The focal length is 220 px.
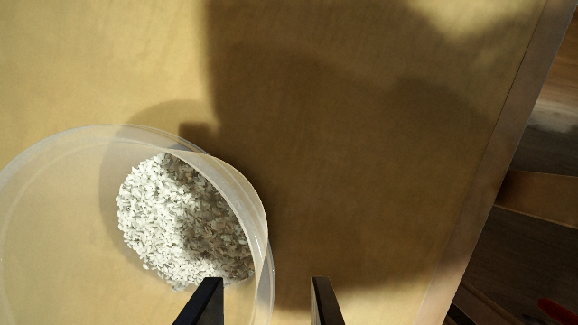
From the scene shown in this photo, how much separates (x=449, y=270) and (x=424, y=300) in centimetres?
2.8

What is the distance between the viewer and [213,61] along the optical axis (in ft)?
0.535

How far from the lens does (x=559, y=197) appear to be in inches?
5.37

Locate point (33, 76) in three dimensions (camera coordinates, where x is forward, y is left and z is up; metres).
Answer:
(0.173, 0.203, 0.068)

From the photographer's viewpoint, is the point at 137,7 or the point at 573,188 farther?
the point at 137,7

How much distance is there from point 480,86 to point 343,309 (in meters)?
0.189

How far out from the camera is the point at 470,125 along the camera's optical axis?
0.153m

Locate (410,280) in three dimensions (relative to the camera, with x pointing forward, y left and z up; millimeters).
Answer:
(161, -90, -87)

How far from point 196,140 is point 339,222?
0.409 ft

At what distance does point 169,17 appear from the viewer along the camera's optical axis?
16.4cm

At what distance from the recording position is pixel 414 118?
0.156 meters

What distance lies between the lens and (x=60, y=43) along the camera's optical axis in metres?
0.170

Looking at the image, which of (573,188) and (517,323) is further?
(517,323)

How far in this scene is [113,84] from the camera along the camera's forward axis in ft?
0.554

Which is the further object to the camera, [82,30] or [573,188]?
[82,30]

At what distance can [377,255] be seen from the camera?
162mm

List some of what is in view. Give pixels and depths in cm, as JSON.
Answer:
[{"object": "white flakes", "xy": [132, 204], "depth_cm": 15.7}]
